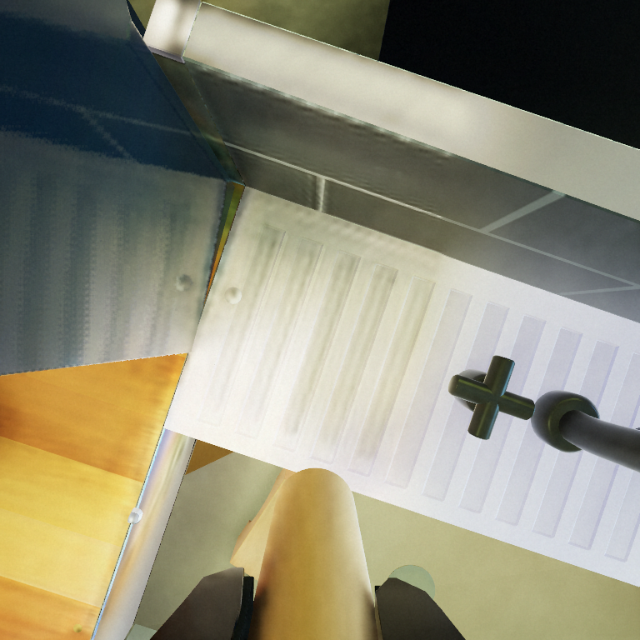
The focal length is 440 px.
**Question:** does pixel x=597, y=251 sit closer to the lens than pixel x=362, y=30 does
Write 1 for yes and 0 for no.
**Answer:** 1

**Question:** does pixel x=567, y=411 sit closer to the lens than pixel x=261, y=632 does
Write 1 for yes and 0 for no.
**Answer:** 0

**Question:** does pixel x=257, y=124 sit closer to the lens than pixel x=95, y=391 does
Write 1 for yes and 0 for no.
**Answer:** 1

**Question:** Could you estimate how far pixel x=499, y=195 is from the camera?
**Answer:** 11.4 cm

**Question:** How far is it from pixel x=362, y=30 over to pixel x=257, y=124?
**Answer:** 75.6 cm

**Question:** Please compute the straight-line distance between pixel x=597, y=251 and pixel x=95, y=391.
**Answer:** 20.3 cm

